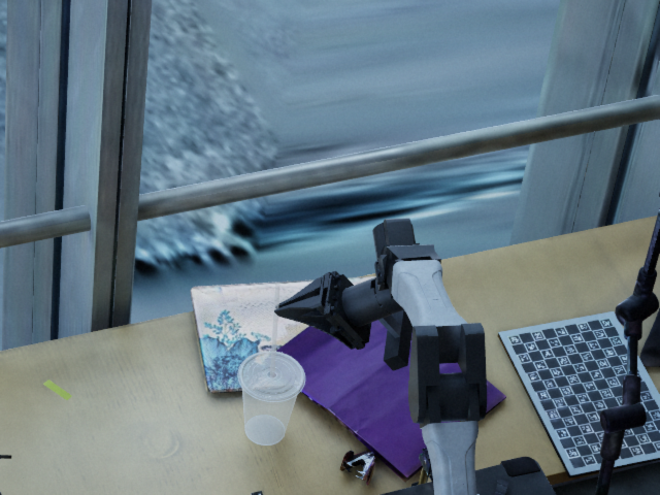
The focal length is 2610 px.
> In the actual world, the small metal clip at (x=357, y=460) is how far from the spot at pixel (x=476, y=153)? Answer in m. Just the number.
0.58
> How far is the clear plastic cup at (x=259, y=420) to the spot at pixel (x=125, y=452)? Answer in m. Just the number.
0.20
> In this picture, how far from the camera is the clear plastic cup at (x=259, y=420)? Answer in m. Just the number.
3.79
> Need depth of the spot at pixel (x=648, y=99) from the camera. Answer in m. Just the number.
4.20
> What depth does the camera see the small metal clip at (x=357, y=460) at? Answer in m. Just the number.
3.81
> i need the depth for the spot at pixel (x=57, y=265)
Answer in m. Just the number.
4.16
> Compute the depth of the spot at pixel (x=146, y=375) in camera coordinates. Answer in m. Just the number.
3.92
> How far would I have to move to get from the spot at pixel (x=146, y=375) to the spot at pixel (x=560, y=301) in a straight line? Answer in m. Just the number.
0.68
